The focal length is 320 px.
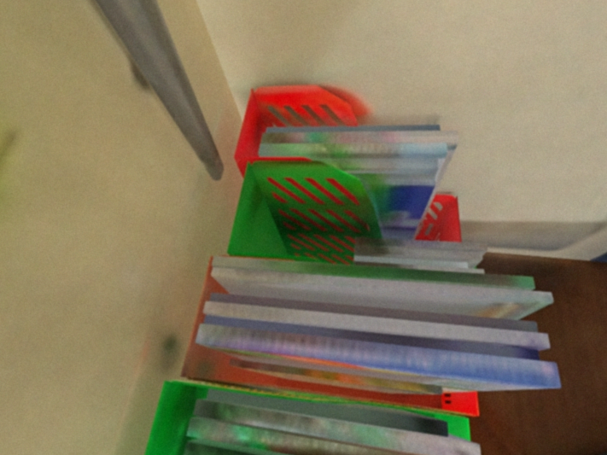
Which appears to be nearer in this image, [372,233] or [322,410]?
[322,410]

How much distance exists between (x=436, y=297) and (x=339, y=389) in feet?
1.131

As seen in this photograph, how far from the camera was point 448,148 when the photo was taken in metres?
0.346

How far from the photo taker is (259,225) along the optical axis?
33.8 centimetres

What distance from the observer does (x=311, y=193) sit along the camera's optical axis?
34.2 centimetres

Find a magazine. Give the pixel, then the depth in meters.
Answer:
[382, 385], 0.233 meters

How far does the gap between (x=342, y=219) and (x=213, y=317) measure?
20.2 cm

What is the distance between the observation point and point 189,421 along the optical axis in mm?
244

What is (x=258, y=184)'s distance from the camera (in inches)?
12.96

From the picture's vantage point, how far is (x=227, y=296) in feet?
0.811

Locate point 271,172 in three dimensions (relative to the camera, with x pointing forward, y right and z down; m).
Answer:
(0.309, -0.032, -0.053)

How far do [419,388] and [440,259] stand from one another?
0.197 meters

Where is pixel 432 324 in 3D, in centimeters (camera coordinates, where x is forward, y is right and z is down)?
(21.4, 8.7, 6.6)

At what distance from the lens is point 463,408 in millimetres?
389

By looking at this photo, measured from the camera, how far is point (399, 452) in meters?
0.222

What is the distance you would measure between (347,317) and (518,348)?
0.110 meters

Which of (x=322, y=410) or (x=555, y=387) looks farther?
(x=322, y=410)

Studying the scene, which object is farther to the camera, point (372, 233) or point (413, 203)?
point (372, 233)

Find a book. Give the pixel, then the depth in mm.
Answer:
(430, 136), 344 mm

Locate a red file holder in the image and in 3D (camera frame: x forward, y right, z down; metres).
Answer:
(309, 94), at (0.345, 0.006, -0.140)
